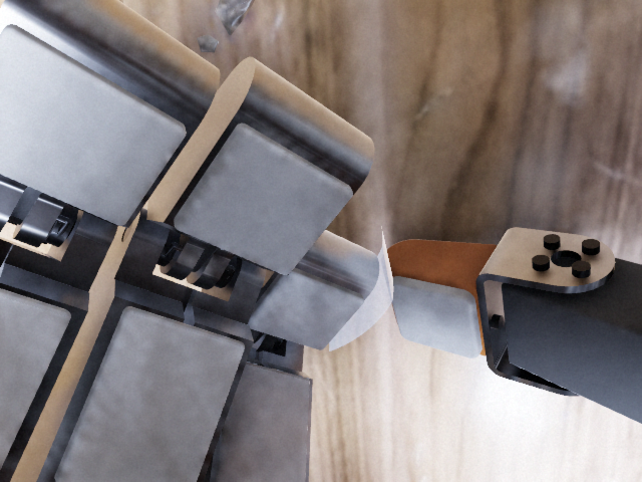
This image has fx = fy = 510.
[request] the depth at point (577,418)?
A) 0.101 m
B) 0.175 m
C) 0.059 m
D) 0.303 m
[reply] B
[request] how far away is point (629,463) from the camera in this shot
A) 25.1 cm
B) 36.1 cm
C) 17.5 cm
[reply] C
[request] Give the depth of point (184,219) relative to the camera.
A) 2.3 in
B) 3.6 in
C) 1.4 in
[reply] B
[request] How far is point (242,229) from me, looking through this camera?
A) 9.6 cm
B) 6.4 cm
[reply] A
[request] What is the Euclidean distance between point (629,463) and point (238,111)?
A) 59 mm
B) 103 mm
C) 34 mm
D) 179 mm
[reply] D
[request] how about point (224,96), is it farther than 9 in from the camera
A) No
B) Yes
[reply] A
